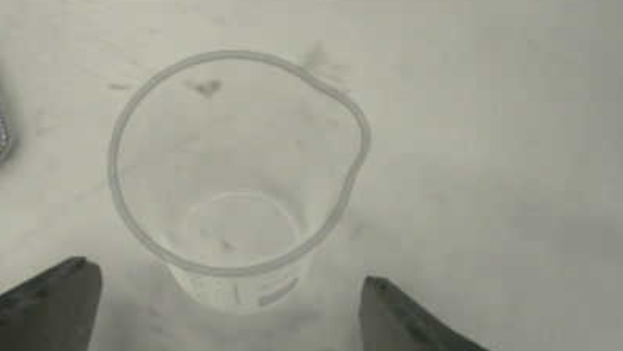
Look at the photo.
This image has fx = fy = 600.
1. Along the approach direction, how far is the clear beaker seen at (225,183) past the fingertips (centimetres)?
3.9 centimetres
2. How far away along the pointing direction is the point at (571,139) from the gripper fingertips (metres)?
0.059 metres
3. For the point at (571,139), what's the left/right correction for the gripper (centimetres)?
10.3 centimetres to the right
